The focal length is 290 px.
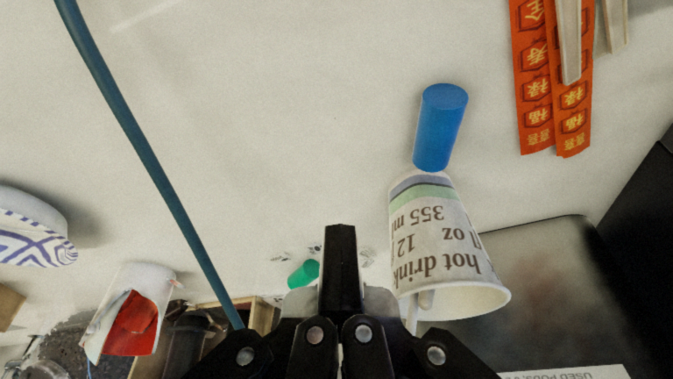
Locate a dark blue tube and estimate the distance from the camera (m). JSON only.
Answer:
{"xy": [71, 10], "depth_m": 0.139}

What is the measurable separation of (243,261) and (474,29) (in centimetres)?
38.8

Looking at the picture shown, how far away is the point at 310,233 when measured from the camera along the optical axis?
0.36m

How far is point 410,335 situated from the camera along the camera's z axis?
84 millimetres

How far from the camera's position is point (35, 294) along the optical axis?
20.76 inches

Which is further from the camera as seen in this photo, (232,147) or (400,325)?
(232,147)

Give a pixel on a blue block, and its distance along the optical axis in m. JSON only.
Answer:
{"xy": [442, 139], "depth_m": 0.203}

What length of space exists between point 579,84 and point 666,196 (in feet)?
0.48

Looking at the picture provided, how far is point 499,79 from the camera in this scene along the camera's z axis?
201 mm

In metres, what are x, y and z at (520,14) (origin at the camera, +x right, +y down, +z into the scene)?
(0.104, -0.099, 0.165)

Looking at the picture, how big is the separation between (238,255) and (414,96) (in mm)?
322

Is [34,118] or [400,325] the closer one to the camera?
[400,325]

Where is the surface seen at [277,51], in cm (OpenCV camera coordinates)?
(-3.7, -8.7, 18.4)

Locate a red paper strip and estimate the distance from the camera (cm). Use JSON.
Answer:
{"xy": [530, 93], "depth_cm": 20.3}

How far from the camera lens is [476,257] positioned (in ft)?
0.68

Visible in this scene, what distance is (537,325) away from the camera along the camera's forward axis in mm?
289

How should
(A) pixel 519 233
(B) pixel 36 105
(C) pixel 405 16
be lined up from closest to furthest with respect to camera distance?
(C) pixel 405 16, (B) pixel 36 105, (A) pixel 519 233

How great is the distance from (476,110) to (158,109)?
0.784 ft

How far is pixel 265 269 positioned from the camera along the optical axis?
1.478 feet

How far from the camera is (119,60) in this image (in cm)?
18.8
